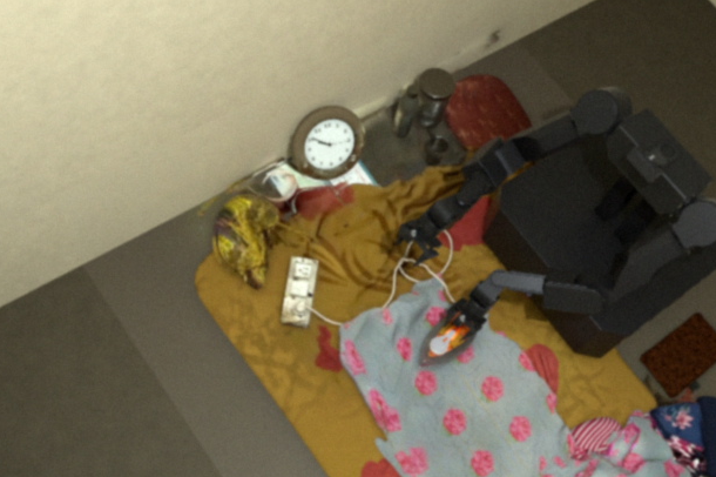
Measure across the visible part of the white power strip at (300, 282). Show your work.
True size ≈ 22.1 cm
Edges: (293, 326), (305, 258)
Size in pixels = √((305 - 293)² + (326 - 258)²) = 69 px
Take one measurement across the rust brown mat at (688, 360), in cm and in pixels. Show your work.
True size ≈ 16.9 cm
Edges: (667, 334), (701, 375)
Size in pixels = √((701 - 667)² + (375 - 334)²) = 53 px
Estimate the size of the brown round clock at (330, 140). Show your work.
True size ≈ 25.4 cm
Edges: (300, 170), (356, 115)
Size in pixels = √((356 - 300)² + (170 - 115)²) = 78 px
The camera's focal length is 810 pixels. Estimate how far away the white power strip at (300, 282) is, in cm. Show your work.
Distance from the camera = focal length × true size / size in pixels = 810 × 22.1 / 69 = 259.4 cm
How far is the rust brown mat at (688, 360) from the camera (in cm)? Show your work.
Distance from the camera = focal length × true size / size in pixels = 810 × 16.9 / 53 = 258.3 cm
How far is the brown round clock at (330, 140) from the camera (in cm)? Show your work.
Distance from the camera = focal length × true size / size in pixels = 810 × 25.4 / 78 = 263.8 cm
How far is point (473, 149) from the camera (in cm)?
283.8
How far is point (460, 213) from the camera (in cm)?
223.3
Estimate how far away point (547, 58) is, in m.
3.103
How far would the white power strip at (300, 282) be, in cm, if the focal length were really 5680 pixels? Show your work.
Distance from the camera = focal length × true size / size in pixels = 5680 × 22.1 / 69 = 1819.2 cm
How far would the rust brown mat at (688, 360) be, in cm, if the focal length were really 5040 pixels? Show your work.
Distance from the camera = focal length × true size / size in pixels = 5040 × 16.9 / 53 = 1607.1 cm
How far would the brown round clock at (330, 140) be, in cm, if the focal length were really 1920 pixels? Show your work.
Distance from the camera = focal length × true size / size in pixels = 1920 × 25.4 / 78 = 625.2 cm
